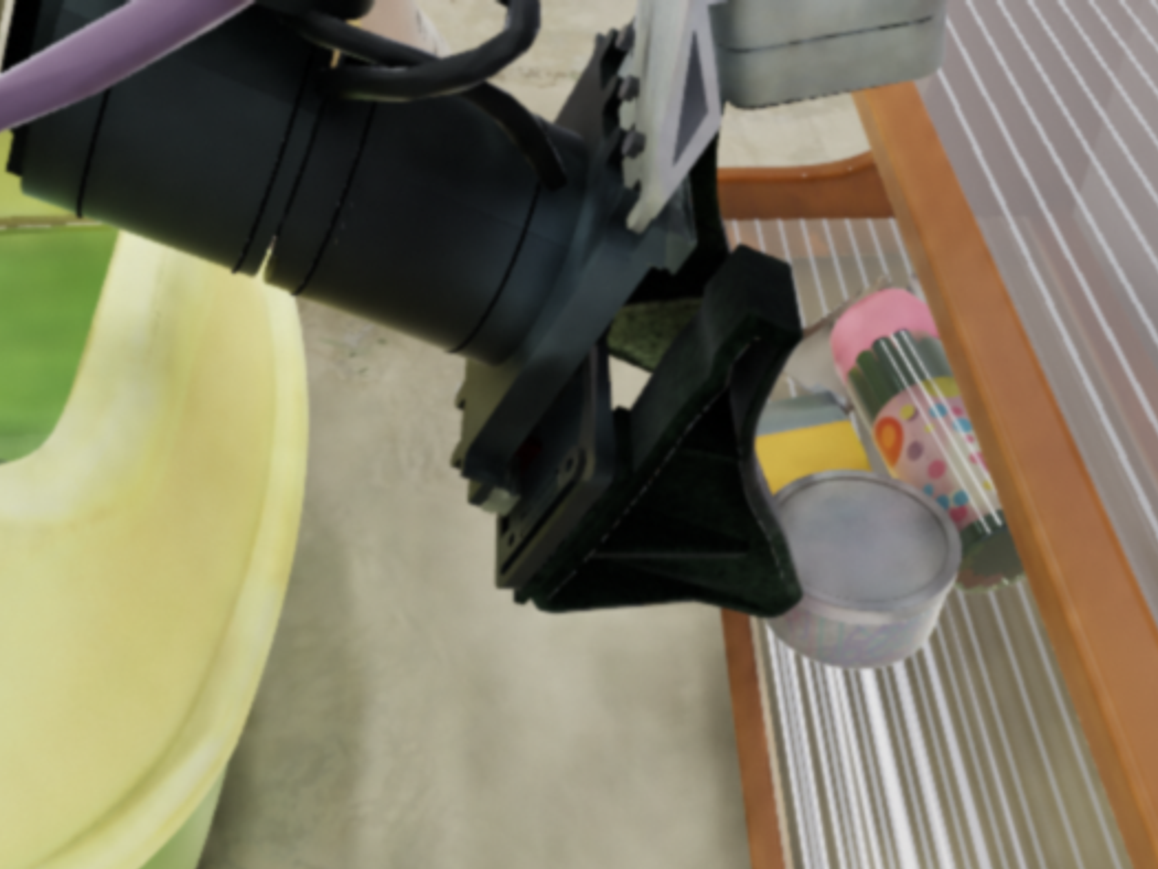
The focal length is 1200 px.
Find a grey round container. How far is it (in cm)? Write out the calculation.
Location: (852, 651)
Edge pixels: (778, 639), (930, 634)
Size in the image = √((930 - 778)² + (639 - 634)²) = 152 px
Physical size ≈ 4.7 cm
Depth = focal length × physical size / size in the image = 1200 × 4.7 / 152 = 37.1 cm
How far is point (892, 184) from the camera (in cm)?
31.8
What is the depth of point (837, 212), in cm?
55.3
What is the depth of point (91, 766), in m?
0.257
